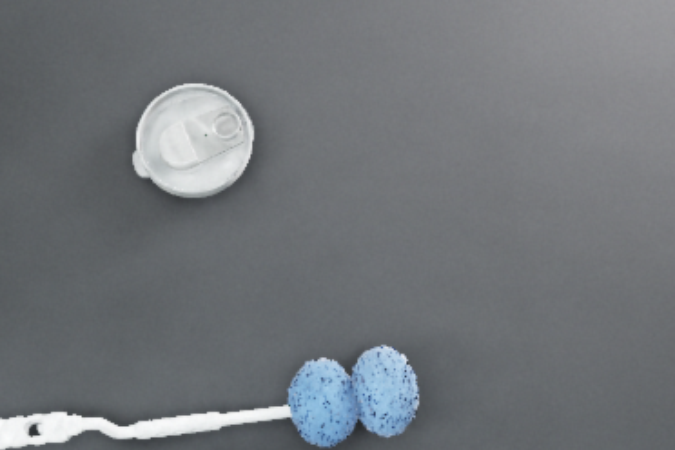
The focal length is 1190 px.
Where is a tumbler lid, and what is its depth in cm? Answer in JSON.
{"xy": [189, 144], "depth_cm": 89.6}
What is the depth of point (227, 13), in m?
0.941
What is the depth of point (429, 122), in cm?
92.9
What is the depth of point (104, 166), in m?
0.906
